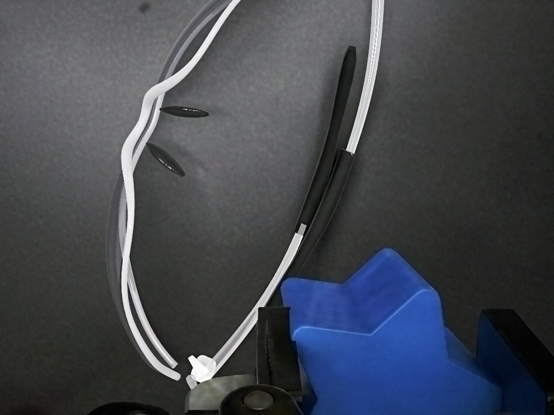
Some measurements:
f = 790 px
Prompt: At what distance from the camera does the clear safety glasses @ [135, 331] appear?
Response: Around 22.2 cm

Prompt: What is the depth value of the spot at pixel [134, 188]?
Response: Around 25.2 cm

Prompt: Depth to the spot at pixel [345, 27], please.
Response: Around 24.6 cm

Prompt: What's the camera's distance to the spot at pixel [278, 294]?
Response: Around 23.1 cm

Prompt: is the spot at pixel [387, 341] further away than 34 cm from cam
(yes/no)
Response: No

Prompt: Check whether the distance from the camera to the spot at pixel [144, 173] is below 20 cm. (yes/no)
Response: No

